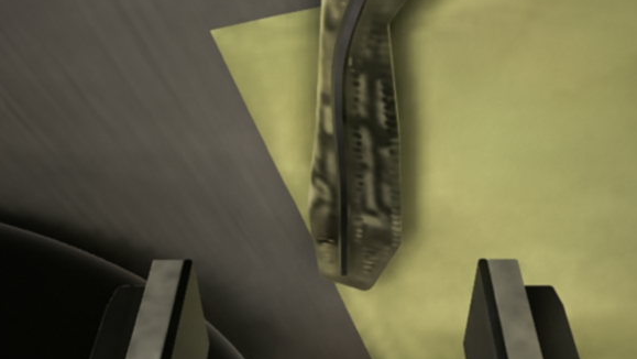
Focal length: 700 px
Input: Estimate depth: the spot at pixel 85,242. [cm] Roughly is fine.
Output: 21 centimetres
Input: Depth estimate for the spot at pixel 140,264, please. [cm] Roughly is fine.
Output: 22 centimetres
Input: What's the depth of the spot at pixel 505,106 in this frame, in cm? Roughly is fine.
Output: 16 centimetres
